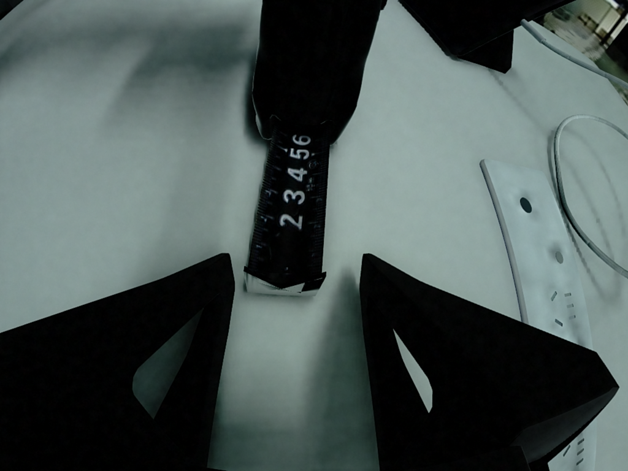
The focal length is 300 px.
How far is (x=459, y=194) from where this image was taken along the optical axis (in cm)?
13.5

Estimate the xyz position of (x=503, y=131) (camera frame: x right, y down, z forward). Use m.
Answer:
(0.129, -0.071, 0.167)

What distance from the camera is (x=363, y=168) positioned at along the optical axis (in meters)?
0.13

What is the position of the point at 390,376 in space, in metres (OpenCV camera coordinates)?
(0.021, 0.038, 0.073)

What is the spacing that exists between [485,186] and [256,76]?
0.410ft

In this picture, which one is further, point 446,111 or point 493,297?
point 446,111

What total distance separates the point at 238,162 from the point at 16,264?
11.6cm

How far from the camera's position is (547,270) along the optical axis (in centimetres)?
12.2

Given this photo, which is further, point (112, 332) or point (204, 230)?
point (204, 230)

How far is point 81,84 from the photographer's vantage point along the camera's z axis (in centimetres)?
13.3

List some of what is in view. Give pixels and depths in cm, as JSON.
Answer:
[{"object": "black tape measure", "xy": [292, 86], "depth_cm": 9.8}, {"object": "white power strip", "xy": [528, 188], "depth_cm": 14.3}, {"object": "white charging cable", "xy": [573, 118], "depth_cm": 17.6}]

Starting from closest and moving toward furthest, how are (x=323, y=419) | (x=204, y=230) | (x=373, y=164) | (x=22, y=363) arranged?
(x=22, y=363), (x=323, y=419), (x=204, y=230), (x=373, y=164)

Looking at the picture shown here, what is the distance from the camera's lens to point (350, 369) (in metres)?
0.10

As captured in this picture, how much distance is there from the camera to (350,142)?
137 millimetres

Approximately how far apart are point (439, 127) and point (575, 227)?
108 mm

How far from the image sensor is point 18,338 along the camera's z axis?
0.086 feet

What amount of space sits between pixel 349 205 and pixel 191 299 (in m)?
0.08

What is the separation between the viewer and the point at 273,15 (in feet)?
0.27
